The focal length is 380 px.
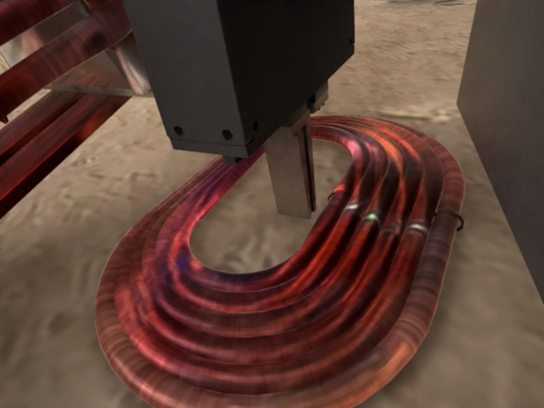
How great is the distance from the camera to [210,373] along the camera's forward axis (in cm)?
17.5

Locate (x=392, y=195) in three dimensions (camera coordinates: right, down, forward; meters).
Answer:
(0.086, -0.006, 0.273)

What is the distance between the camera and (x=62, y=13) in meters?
0.306

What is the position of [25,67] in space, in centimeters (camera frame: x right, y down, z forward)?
(-12.4, -6.8, 19.1)

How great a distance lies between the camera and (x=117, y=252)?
248mm

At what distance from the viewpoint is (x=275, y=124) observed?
181 mm

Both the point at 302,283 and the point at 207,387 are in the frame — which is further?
the point at 302,283

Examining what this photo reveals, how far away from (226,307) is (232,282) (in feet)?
0.054

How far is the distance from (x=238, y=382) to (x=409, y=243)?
0.420 ft

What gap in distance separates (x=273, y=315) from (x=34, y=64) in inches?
6.97

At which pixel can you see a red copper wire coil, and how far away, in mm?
[286, 325], 194 mm

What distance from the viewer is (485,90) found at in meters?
0.225

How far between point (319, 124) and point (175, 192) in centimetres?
15.9

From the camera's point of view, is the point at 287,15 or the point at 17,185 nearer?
the point at 287,15

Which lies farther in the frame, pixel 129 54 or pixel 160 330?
pixel 129 54

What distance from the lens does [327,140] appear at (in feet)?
1.207

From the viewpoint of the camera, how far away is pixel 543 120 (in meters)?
0.151

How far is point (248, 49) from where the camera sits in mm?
151
